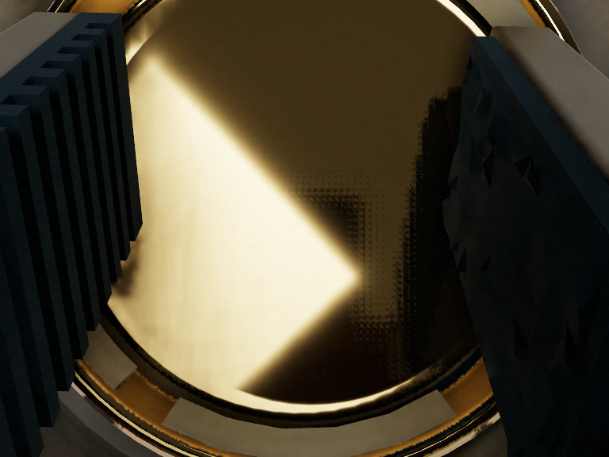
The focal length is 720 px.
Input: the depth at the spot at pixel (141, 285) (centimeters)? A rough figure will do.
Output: 8
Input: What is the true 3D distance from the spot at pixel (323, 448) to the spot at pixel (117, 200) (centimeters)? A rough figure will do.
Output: 3
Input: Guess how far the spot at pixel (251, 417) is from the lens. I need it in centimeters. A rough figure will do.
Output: 8
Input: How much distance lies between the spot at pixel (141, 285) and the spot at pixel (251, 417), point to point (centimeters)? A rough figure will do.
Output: 2
